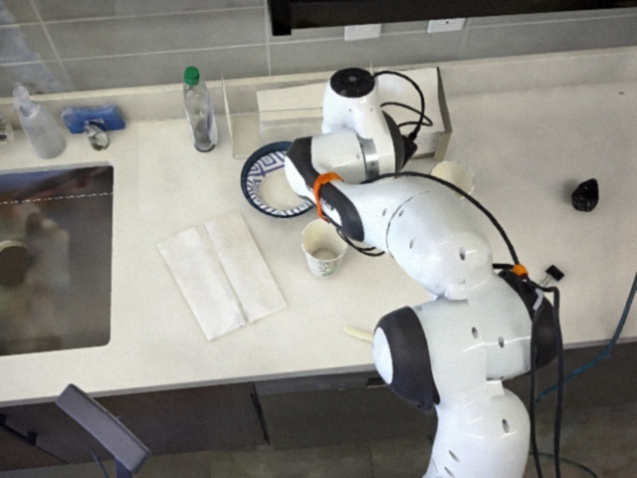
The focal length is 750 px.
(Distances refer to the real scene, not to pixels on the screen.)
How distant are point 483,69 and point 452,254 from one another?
867 mm

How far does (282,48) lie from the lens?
1.486 meters

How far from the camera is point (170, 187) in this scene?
1.561 m

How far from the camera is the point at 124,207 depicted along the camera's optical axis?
1.540 meters

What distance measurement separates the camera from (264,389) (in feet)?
4.831

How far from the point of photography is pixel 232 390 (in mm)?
1486

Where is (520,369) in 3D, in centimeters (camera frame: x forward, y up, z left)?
(85.3, -14.9, -23.0)

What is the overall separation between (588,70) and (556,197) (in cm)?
30.9

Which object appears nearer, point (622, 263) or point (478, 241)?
point (478, 241)

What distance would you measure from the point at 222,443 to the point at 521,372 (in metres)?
1.299

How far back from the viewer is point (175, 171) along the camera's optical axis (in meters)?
1.578

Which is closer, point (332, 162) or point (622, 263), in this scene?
point (332, 162)

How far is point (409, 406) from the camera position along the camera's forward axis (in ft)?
5.764

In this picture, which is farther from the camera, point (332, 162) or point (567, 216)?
point (567, 216)

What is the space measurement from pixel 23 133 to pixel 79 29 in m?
0.345

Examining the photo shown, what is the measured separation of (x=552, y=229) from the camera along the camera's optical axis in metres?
1.529

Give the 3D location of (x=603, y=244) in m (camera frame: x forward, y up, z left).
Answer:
(1.516, -0.011, -0.577)
